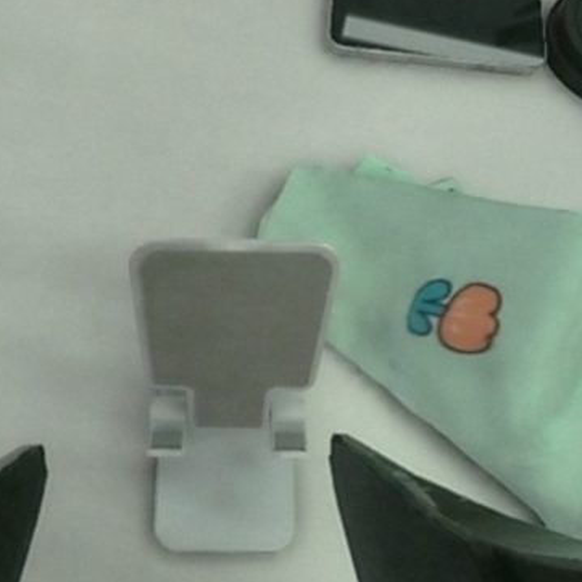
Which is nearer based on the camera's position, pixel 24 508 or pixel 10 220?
pixel 24 508

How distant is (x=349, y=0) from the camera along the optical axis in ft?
1.106

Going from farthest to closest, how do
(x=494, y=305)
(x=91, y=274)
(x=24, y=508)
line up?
1. (x=91, y=274)
2. (x=494, y=305)
3. (x=24, y=508)

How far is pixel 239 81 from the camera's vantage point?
0.316 m

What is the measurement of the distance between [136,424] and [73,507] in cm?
4.9

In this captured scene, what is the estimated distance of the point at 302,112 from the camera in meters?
0.314

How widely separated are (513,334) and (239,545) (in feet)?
0.518

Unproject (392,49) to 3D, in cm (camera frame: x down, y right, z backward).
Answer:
(-16.1, 6.4, -33.0)

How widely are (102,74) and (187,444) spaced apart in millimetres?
247

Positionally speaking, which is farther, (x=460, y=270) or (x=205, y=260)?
(x=460, y=270)

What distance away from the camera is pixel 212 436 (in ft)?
0.749

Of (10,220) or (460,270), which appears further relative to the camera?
(10,220)

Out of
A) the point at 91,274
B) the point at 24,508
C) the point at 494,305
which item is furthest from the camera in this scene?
the point at 91,274

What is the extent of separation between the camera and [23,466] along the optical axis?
114 mm

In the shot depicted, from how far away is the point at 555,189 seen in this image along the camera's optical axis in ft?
1.050

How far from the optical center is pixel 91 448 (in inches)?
8.84

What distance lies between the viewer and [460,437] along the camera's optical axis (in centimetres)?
24.2

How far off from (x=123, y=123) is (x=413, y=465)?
0.264 m

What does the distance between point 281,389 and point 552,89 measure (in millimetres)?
297

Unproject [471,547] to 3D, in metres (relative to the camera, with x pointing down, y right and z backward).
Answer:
(0.039, 0.026, -0.075)

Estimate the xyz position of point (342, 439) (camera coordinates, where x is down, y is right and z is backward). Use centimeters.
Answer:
(4.2, 1.3, -13.6)

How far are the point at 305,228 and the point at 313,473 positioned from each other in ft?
0.422

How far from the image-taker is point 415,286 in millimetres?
248
